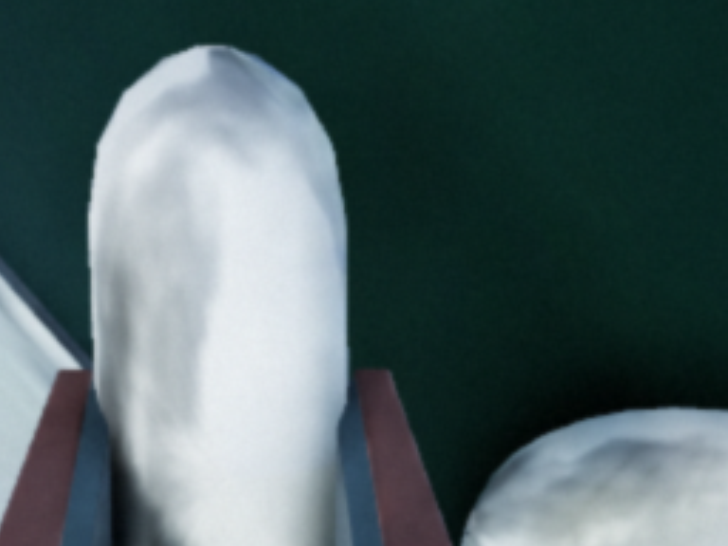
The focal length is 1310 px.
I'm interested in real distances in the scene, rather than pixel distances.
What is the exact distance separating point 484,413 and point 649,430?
0.033 m

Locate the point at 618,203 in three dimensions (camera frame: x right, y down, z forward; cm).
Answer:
(4.7, -1.3, 25.2)

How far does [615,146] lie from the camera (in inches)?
9.84

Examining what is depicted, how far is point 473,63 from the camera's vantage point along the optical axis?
24.5cm

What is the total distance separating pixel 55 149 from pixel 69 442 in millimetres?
106

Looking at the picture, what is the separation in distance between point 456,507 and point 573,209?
6.2cm

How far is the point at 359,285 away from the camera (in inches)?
9.79

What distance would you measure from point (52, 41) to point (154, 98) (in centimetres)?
8.9

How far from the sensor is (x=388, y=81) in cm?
24.3

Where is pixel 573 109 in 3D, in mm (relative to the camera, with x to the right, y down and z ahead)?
(38, -30, 248)

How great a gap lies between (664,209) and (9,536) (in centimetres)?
15.9

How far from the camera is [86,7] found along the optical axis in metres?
0.235

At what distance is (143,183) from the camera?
0.483 feet

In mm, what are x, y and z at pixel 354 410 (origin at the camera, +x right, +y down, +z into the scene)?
(-1, 16, 155)

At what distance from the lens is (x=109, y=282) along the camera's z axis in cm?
14.7

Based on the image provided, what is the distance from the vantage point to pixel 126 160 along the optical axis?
150mm

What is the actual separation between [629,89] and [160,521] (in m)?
0.140

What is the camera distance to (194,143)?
148mm
